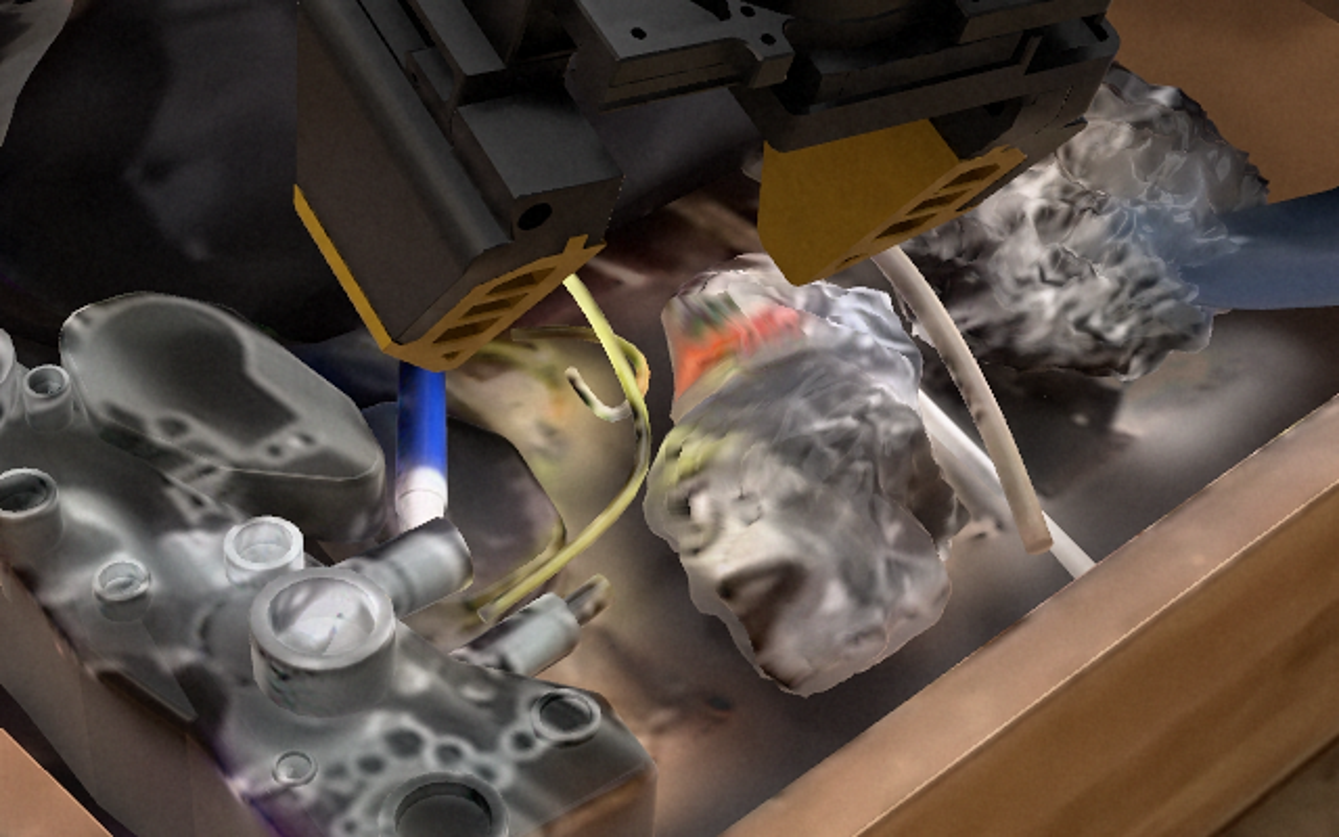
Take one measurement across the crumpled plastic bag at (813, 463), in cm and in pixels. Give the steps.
Physical span ≈ 6.7 cm
Edge pixels: (644, 515), (926, 429)
Span in the image = √((926 − 644)² + (515 − 429)²) = 295 px
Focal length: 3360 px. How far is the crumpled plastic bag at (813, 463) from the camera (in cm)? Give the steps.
Depth = focal length × physical span ÷ span in the image = 3360 × 6.7 ÷ 295 = 76.3 cm
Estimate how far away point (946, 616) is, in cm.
75.1
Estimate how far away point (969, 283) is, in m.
0.790
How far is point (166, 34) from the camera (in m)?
0.748
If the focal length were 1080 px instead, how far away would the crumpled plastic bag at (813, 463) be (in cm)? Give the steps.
Depth = focal length × physical span ÷ span in the image = 1080 × 6.7 ÷ 295 = 24.5 cm
